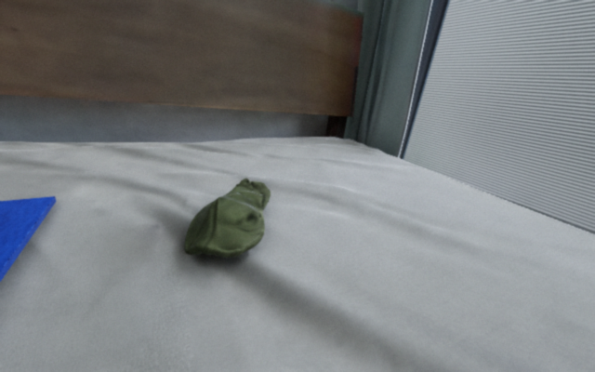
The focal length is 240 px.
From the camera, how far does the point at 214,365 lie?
0.181m

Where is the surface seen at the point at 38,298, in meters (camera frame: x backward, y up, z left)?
(-0.219, -0.102, 0.237)

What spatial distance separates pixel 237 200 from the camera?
0.316 m

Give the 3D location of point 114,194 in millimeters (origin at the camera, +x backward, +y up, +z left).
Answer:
(-379, -14, 289)

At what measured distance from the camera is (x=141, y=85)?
683mm

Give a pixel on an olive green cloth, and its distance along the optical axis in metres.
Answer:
(238, 227), 0.267 metres

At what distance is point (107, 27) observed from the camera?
1.998 ft

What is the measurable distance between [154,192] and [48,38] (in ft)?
1.748

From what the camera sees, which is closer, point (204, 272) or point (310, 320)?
point (310, 320)

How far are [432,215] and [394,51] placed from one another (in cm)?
64.3

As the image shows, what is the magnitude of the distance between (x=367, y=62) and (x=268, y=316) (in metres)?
1.068

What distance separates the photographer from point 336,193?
462 millimetres

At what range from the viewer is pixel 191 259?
0.277 m

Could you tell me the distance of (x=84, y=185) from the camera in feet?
1.290

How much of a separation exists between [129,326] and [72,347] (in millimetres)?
37

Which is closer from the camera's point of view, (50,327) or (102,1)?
(50,327)

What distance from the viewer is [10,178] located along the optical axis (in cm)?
38.8

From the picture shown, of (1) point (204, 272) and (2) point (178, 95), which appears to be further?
(2) point (178, 95)
